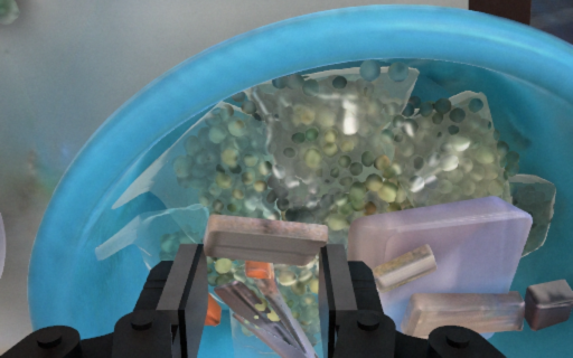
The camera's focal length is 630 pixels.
<question>Shift the hand to face the grey orange utensil: how much over and up or down? Roughly is fine.</question>
<answer>0.01 meters to the right / 0.08 meters down</answer>
<question>How big is the sideways gap from the hand to the small rectangular block @ (388, 279), and which way? Roughly is fine.</question>
<answer>0.05 meters to the right</answer>
<question>What is the separation between the fingertips and the pea bag @ (229, 178)? Roughly is fine.</question>
<answer>0.08 meters</answer>
<question>How far must you still advance to be level with the grey orange utensil? Roughly is fine.</question>
<answer>0.09 meters</answer>
